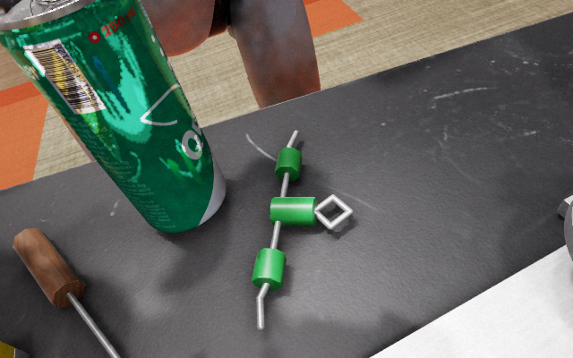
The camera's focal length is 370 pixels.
Tell me how far into the scene the rod at (272, 279) sits, measured from the camera.
Around 174 millimetres.
The green can at (88, 60) is how far from the camera?
Around 131 millimetres.
Now determine: pixel (545, 99) or the gaff at (53, 265), which is farther from the camera?
Pixel (545, 99).
does pixel (517, 345) sit further than 80 millimetres away from the lens
Answer yes or no.
Yes.
